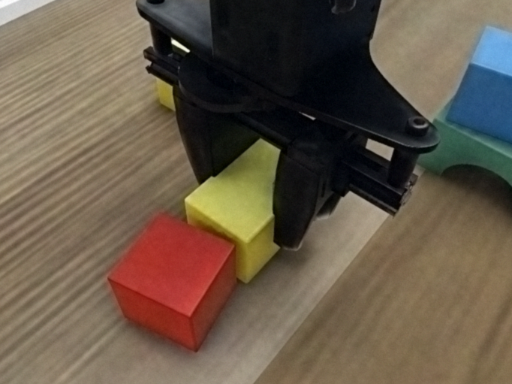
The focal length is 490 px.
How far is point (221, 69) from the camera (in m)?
0.137
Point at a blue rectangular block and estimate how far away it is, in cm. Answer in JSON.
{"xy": [498, 79], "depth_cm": 17.8}
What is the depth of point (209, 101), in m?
0.140
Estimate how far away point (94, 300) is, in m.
0.174
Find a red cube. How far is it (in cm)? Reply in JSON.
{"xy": [167, 291], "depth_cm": 14.7}
